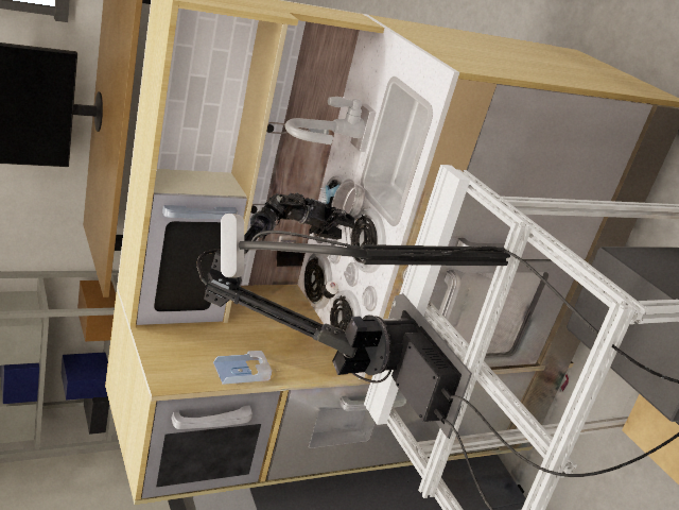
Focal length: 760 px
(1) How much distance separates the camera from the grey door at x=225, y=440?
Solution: The depth is 5.2 feet.
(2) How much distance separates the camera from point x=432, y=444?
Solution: The depth is 4.5 feet.
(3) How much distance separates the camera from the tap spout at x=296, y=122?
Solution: The depth is 5.0 feet.
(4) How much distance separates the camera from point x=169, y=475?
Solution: The depth is 5.2 feet.
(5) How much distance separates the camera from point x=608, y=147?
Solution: The depth is 5.2 feet.
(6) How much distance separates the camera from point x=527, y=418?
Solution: The depth is 3.5 feet.
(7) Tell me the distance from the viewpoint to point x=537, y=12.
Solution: Roughly 6.7 feet from the viewpoint.
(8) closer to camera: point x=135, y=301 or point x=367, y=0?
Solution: Point x=135, y=301 is closest.
